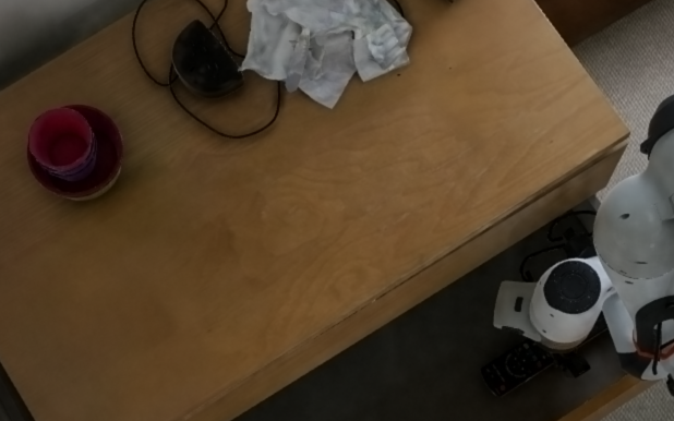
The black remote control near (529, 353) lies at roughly 2.49 m from the camera.
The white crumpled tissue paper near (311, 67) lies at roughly 2.12 m from the camera.
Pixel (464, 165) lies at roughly 2.14 m from the camera.
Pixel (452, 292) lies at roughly 2.55 m from the camera.
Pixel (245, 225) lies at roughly 2.13 m from the camera.
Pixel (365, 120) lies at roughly 2.16 m from the camera.
